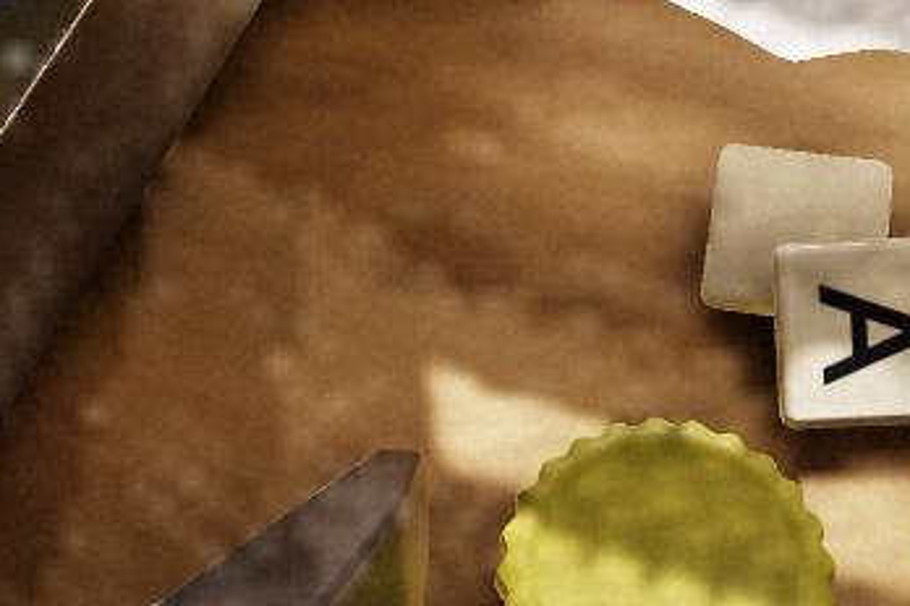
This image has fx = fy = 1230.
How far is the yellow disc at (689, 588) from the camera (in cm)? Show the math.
Physical size ≈ 3.1 cm
Endpoints: (499, 568), (836, 605)
Apparent size = √((836 - 499)² + (605 - 568)²) = 339 px
Depth = focal length × physical size / apparent size = 1230 × 3.1 / 339 = 11.2 cm
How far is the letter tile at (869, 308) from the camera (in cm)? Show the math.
Physical size ≈ 1.8 cm
Endpoints: (866, 240), (875, 425)
Apparent size = √((875 - 866)² + (425 - 240)²) = 185 px
Depth = focal length × physical size / apparent size = 1230 × 1.8 / 185 = 12.0 cm
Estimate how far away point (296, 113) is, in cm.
14.6
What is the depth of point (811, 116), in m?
0.141
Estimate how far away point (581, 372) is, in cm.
13.1
